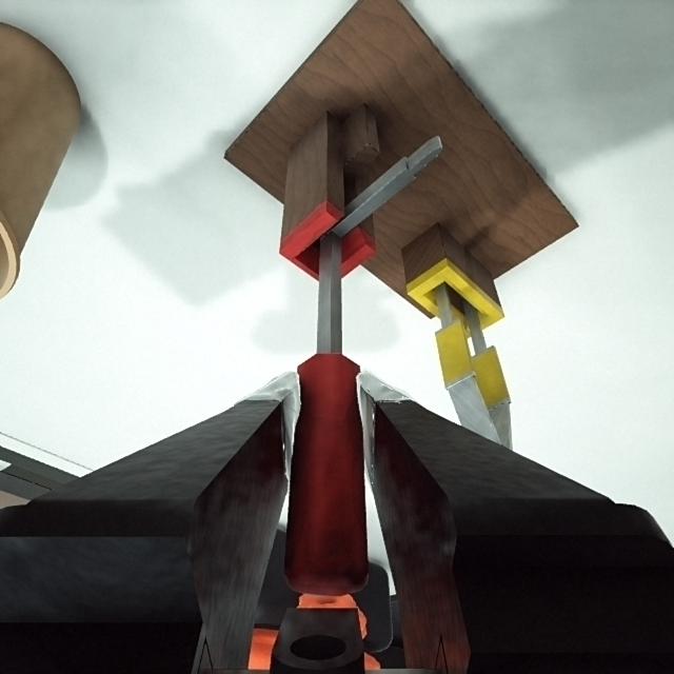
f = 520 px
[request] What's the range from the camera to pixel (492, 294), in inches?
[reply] 10 in or so.
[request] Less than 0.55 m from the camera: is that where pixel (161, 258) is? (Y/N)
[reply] Y
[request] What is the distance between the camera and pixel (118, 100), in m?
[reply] I'd say 0.22 m.
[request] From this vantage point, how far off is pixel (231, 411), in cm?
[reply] Its depth is about 10 cm.
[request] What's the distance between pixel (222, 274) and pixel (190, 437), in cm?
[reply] roughly 21 cm
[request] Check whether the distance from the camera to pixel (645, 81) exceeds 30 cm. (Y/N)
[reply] N
